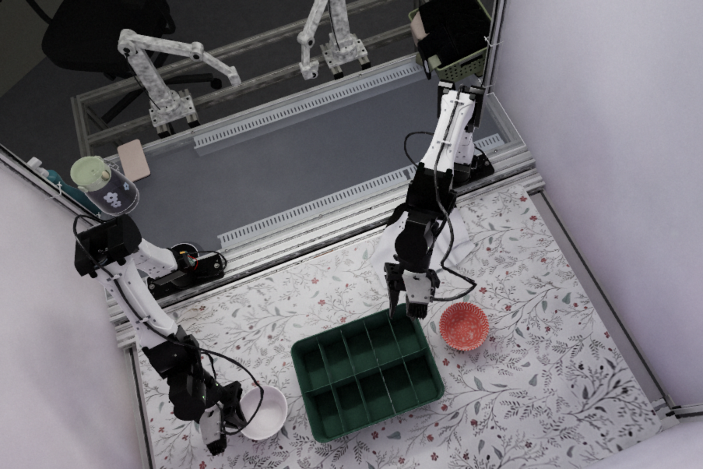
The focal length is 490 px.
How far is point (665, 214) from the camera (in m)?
0.95
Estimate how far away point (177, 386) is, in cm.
93.0
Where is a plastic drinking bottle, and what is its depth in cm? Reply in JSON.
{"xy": [124, 191], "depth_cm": 133.8}
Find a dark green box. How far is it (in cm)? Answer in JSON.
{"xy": [335, 372], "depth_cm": 119.1}
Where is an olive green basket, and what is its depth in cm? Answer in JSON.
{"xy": [441, 75], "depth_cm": 146.1}
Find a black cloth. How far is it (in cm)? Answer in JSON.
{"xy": [470, 25], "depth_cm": 140.8}
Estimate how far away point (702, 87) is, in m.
0.76
